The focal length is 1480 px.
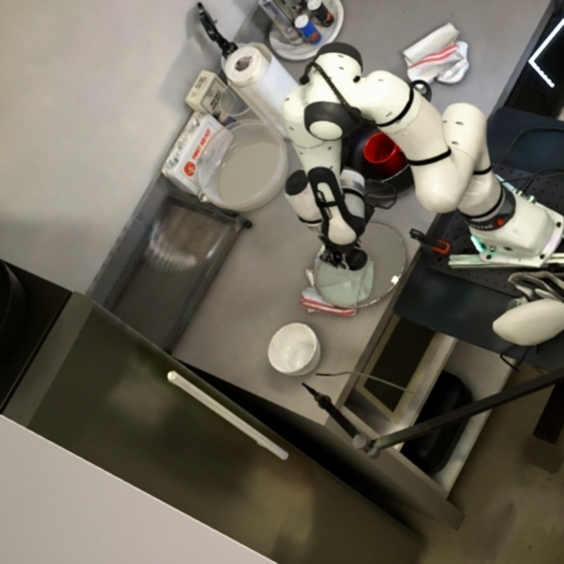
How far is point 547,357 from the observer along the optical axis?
3.331 m

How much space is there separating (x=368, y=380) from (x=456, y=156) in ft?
2.648

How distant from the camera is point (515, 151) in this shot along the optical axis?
361.2 centimetres

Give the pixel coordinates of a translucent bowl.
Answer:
[247, 147]

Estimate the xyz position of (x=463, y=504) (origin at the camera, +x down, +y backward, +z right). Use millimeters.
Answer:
(651, -4333, 530)

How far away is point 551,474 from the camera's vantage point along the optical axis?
4.247m

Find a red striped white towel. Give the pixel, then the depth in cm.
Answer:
(440, 60), 382.1 cm

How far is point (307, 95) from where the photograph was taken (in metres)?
3.050

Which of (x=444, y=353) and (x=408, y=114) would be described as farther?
(x=444, y=353)

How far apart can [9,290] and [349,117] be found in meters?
0.785

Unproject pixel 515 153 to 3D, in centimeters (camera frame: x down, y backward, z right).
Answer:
(-31.5, -360.9, 57.1)

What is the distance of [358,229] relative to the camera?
10.978 feet

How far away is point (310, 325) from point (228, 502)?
0.523 metres

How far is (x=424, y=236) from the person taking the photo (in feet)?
11.718

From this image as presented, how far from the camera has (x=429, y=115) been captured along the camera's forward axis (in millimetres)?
3087

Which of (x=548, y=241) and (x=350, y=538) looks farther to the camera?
(x=350, y=538)

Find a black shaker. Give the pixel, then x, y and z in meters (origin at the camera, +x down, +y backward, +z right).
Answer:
[322,17], at (-0.727, -4.075, 0.110)

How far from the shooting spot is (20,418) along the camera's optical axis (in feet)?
9.477

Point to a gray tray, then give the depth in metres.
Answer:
[171,294], 3.962 metres

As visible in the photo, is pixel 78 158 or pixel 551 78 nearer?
pixel 551 78

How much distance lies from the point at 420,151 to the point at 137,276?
3.867ft

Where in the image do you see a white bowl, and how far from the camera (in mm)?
(297, 338), 3686 mm
